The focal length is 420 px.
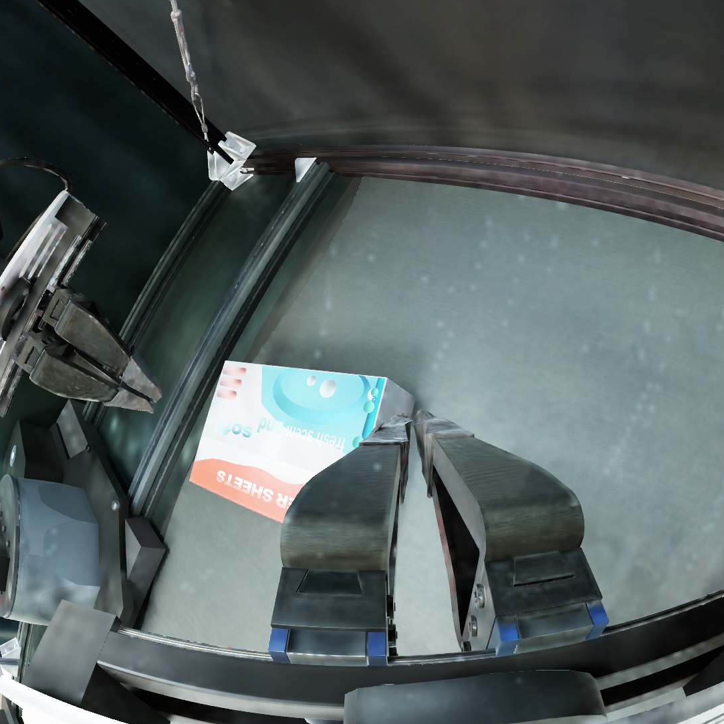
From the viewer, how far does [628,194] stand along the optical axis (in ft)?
0.58

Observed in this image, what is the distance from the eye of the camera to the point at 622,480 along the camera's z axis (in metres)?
0.15

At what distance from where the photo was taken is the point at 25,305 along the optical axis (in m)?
0.19

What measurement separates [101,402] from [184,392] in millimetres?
185

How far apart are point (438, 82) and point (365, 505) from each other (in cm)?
23.7

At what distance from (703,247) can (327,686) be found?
0.24m

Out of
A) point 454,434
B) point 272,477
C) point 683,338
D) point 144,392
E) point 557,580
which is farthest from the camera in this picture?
point 144,392

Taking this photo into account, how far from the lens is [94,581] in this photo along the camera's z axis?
0.848ft

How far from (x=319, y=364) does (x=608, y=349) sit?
0.555 feet

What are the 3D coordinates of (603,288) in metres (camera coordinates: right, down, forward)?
(0.122, -0.037, 0.188)

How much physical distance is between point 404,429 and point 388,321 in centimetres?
13.0

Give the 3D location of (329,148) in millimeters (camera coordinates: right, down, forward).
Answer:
(-30, -180, 327)

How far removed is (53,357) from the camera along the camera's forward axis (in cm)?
19.8

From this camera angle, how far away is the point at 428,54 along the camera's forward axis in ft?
0.63

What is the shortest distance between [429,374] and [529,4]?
0.19 metres

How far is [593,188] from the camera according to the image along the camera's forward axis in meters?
0.19

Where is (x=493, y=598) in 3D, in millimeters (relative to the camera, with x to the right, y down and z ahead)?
(21, 39, 61)

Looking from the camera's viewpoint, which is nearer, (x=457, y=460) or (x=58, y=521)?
(x=457, y=460)

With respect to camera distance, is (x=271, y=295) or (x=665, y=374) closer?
(x=665, y=374)

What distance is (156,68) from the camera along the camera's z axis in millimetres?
320

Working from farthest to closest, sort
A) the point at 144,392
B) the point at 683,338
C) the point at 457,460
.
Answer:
the point at 144,392 → the point at 683,338 → the point at 457,460

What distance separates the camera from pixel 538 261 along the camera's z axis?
21.3cm

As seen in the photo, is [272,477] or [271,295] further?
[271,295]
